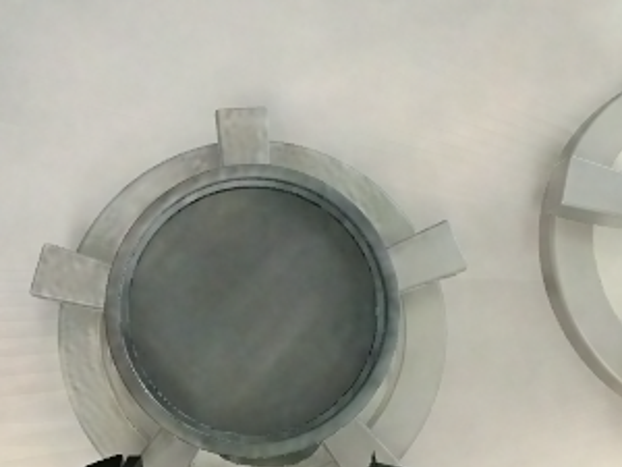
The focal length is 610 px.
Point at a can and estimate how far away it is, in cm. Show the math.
Position in the image: (206, 295)
Edge pixels: (147, 205), (356, 414)
Span in pixels = √((356 − 147)² + (414 − 205)²) = 296 px
Actual span ≈ 6.5 cm
Distance = focal length × actual span / span in pixels = 610 × 6.5 / 296 = 13.4 cm
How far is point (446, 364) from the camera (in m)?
0.213
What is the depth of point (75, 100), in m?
0.219
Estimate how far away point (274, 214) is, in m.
0.140
